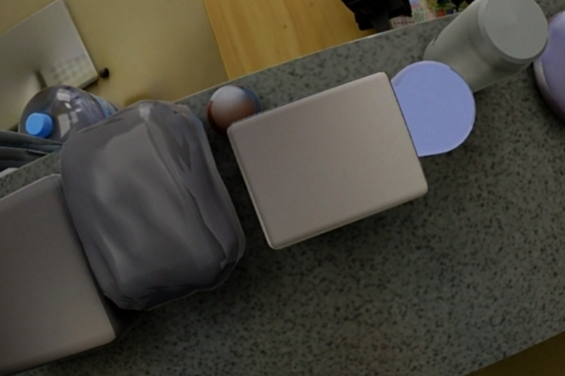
(1) width of the grey bag, in millimeters?
Solution: 162 mm
(2) What is the width of the light beige-grey box located at x=340, y=137, in millimeters?
Solution: 139 mm
(3) What distance separates the grey bag located at x=148, y=236 from the grey-white canister located at x=498, y=25, in millimeters?
Solution: 378 mm
